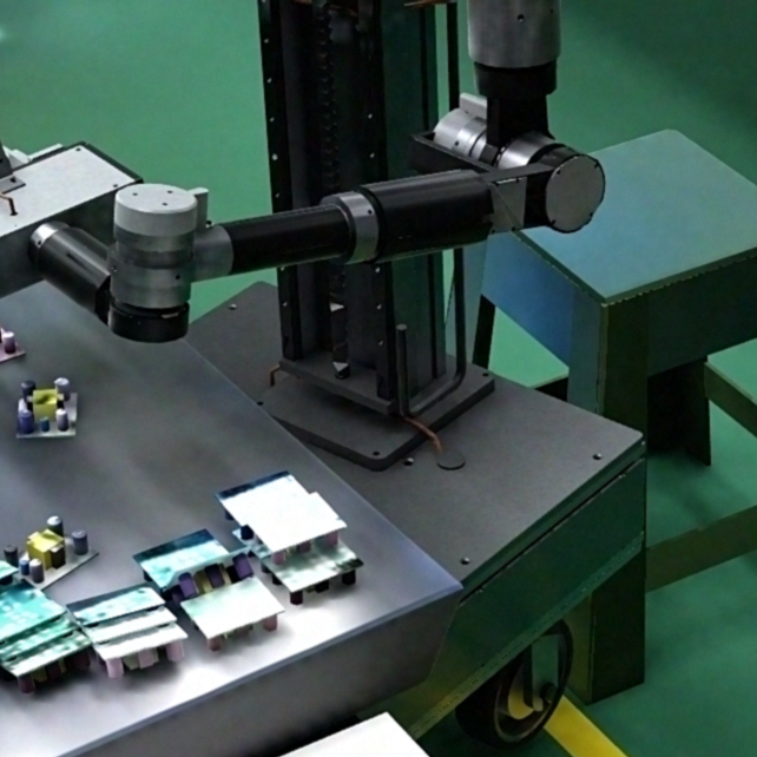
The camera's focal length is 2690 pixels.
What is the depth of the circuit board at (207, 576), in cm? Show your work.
True span ≈ 5.4 cm
Opposite edges: (171, 594), (247, 557)
Span in pixels = √((247 - 171)² + (594 - 557)²) = 85 px
Depth = focal length · true span / span in pixels = 2690 · 5.4 / 85 = 170.9 cm
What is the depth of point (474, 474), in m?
2.569
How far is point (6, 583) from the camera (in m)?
1.672
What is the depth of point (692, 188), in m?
2.845
